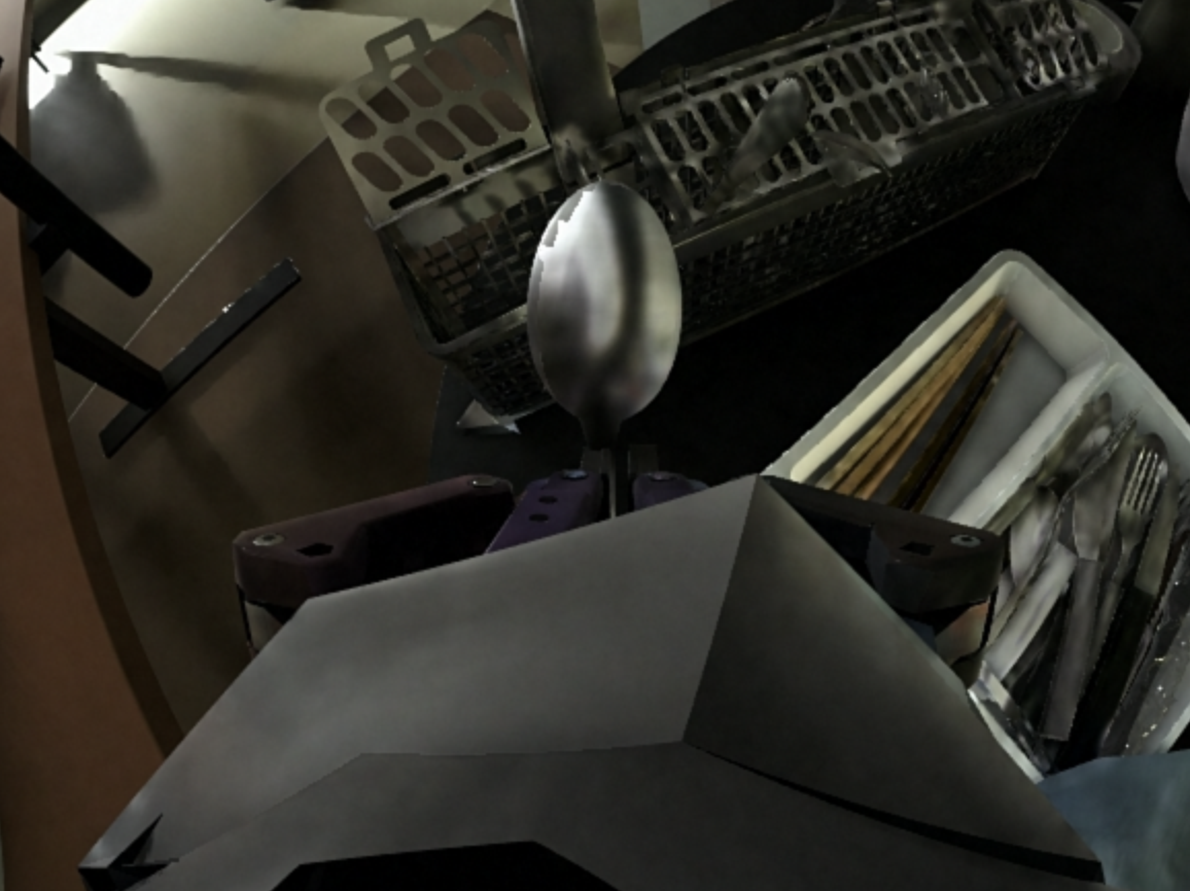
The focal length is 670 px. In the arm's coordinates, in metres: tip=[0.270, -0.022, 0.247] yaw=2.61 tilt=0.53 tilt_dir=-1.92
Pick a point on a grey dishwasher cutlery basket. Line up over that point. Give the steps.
Grey dishwasher cutlery basket: at (567, 147)
Going straight down, the gripper lands at: (657, 562)
Error right in the picture ≈ -0.030 m
Error up in the picture ≈ 0.171 m
Picture right, in the arm's axes = (cos(yaw), sin(yaw)) = (cos(2.61), sin(2.61)) = (-0.862, 0.507)
Picture up, in the arm's axes = (-sin(yaw), cos(yaw)) = (-0.507, -0.862)
Move = error right × picture right + error up × picture up = -0.030 × (-0.862, 0.507) + 0.171 × (-0.507, -0.862) = (-0.061, -0.163) m
Goal = tip + move = (0.270, -0.022) + (-0.061, -0.163) = (0.209, -0.185) m
Length of the move = √((-0.061)² + (-0.163)²) = 0.174 m
Lined up before moving (within 0.02 m)? 0.174 ≥ 0.02, so no
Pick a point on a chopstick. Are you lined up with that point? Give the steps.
Chopstick: at (898, 494)
Going straight down, the gripper lands at: (657, 562)
Error right in the picture ≈ 0.138 m
Error up in the picture ≈ 0.029 m
Picture right, in the arm's axes = (cos(yaw), sin(yaw)) = (cos(2.61), sin(2.61)) = (-0.862, 0.507)
Picture up, in the arm's axes = (-sin(yaw), cos(yaw)) = (-0.507, -0.862)
Move = error right × picture right + error up × picture up = 0.138 × (-0.862, 0.507) + 0.029 × (-0.507, -0.862) = (-0.134, 0.045) m
Goal = tip + move = (0.270, -0.022) + (-0.134, 0.045) = (0.136, 0.023) m
Length of the move = √((-0.134)² + 0.045²) = 0.141 m
Lined up (within 0.02 m)? 0.141 ≥ 0.02, so no
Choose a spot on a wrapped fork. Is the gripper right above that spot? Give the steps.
Wrapped fork: at (1166, 673)
Going straight down, the gripper lands at: (657, 562)
Error right in the picture ≈ 0.296 m
Error up in the picture ≈ -0.100 m
Picture right, in the arm's axes = (cos(yaw), sin(yaw)) = (cos(2.61), sin(2.61)) = (-0.862, 0.507)
Picture up, in the arm's axes = (-sin(yaw), cos(yaw)) = (-0.507, -0.862)
Move = error right × picture right + error up × picture up = 0.296 × (-0.862, 0.507) + (-0.100) × (-0.507, -0.862) = (-0.204, 0.236) m
Goal = tip + move = (0.270, -0.022) + (-0.204, 0.236) = (0.066, 0.214) m
Length of the move = √((-0.204)² + 0.236²) = 0.312 m
Lined up (within 0.02 m)? 0.312 ≥ 0.02, so no
